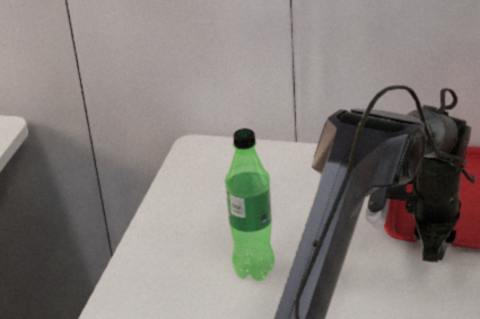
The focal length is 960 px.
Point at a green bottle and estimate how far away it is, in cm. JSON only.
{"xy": [247, 187], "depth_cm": 130.5}
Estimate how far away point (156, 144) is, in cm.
179.7
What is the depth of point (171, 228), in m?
1.536
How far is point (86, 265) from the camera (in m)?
2.048
